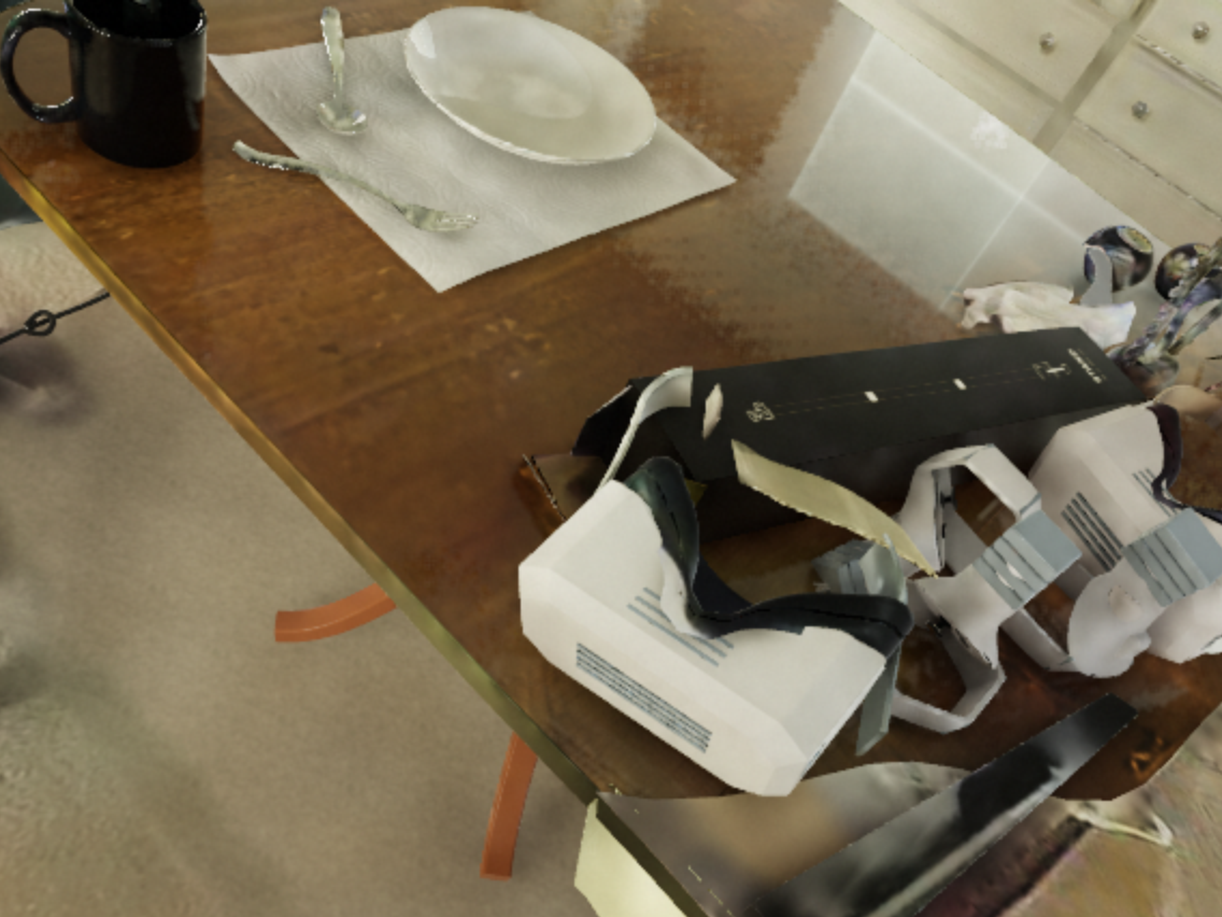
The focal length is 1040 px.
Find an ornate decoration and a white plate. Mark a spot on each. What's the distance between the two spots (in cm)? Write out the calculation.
Ornate decoration: pixel (1145, 375), depth ≈ 92.3 cm
White plate: pixel (551, 110), depth ≈ 90.5 cm
Gap across the image ≈ 57.4 cm
Depth gap = 92.3 - 90.5 = 1.8 cm
Distance = sqrt(gap across the image^2 + depth gap^2) = sqrt(57.4^2 + 1.8^2) = 57.4 cm
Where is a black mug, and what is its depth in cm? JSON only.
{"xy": [125, 87], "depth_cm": 65.4}
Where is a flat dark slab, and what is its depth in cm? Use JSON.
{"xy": [881, 892], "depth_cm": 53.3}
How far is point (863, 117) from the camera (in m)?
1.119
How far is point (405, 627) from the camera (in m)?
1.471
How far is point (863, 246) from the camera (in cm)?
95.3
